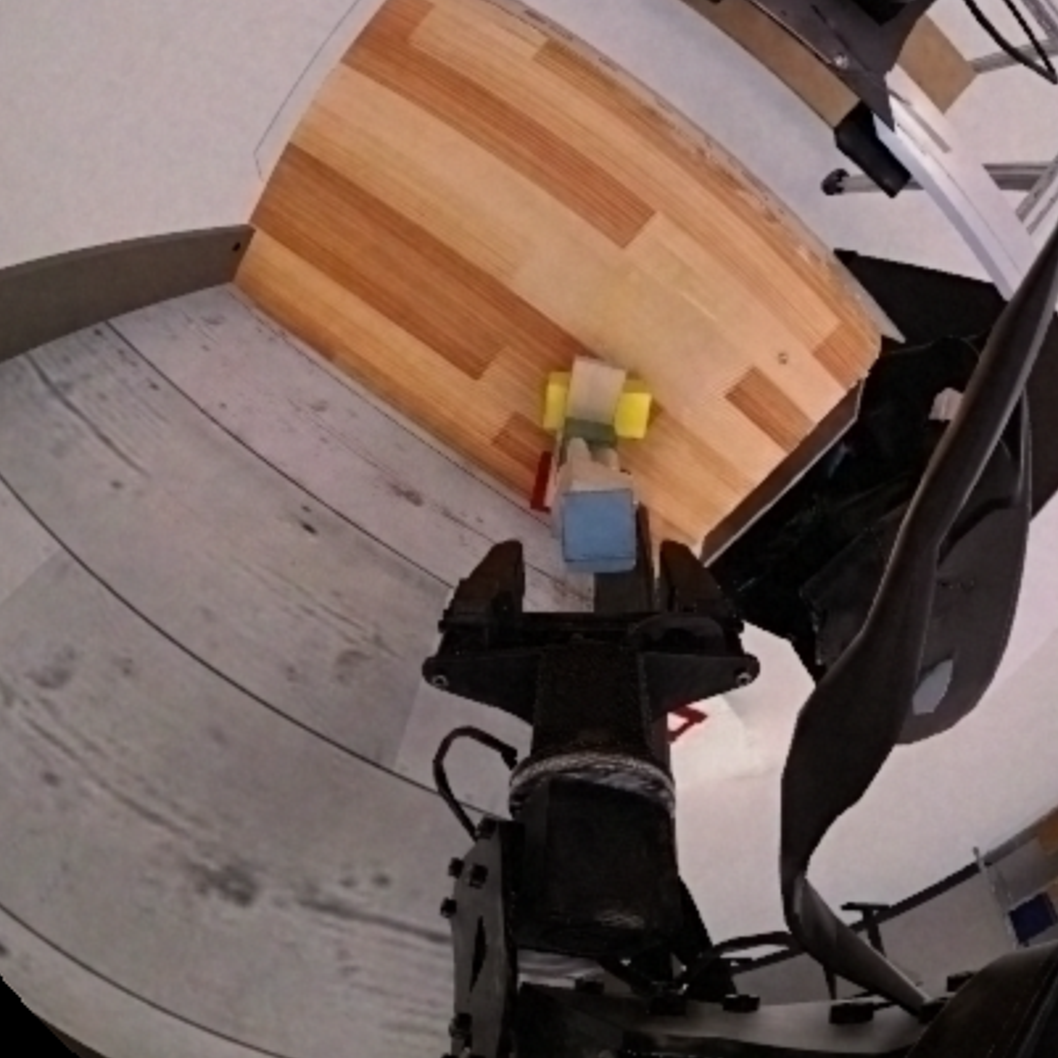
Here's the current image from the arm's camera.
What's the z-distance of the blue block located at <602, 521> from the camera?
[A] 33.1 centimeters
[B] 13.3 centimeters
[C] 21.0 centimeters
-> [C]
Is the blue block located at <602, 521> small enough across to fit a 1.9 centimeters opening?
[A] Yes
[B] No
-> [B]
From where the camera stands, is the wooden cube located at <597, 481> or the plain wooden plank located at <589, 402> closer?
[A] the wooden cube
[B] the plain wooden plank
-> [A]
